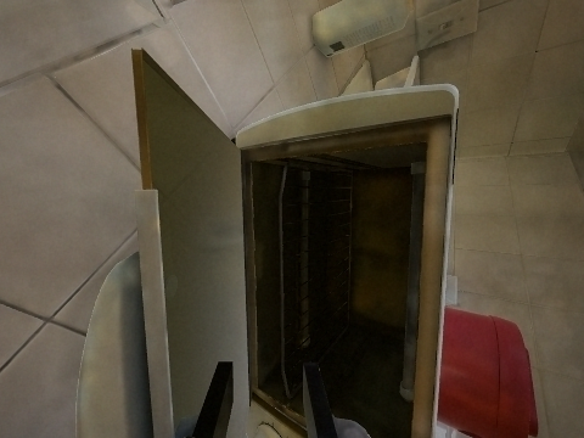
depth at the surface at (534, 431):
0.220 metres
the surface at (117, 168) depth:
0.161 metres
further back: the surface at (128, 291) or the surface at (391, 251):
the surface at (391, 251)
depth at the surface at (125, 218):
0.167 metres
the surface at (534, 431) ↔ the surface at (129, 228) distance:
0.387 metres
